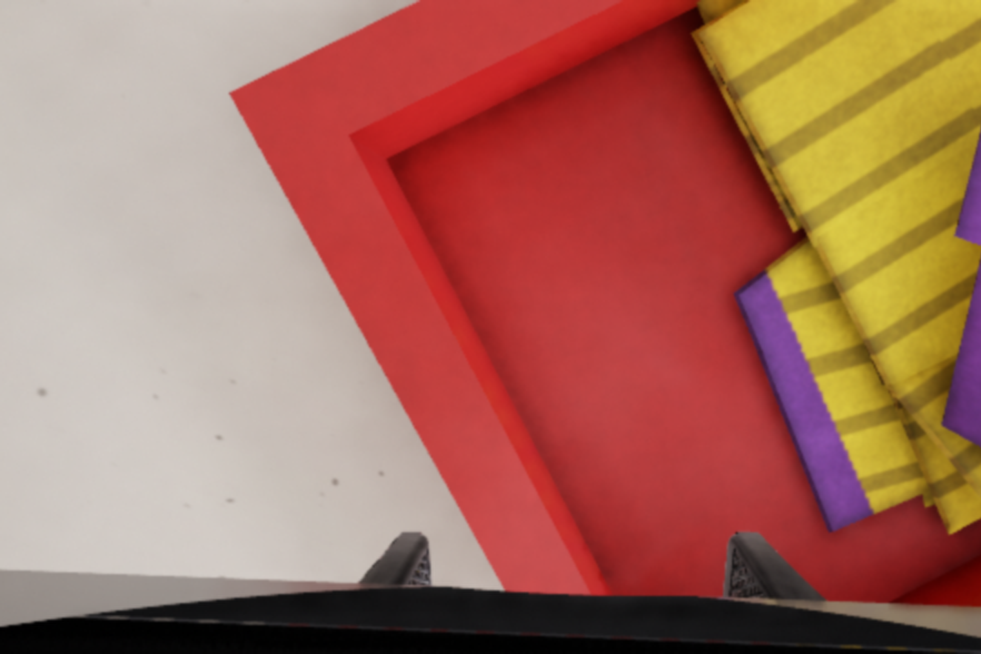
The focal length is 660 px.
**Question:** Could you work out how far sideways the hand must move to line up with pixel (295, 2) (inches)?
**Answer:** Left 3.7 inches

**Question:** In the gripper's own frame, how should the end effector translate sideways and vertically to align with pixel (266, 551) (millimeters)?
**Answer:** Left 115 millimeters, then down 71 millimeters

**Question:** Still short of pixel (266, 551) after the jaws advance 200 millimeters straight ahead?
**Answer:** No

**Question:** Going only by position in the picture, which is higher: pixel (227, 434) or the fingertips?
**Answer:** Pixel (227, 434)

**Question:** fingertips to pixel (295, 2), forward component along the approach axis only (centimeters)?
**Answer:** 13.5 centimeters

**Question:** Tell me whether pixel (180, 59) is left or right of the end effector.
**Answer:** Left

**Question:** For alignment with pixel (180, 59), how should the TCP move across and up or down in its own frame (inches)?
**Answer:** Left 5.2 inches, then up 4.1 inches

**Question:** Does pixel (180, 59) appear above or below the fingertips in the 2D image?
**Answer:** Above

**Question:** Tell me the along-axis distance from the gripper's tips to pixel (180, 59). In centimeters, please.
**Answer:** 12.8 centimeters

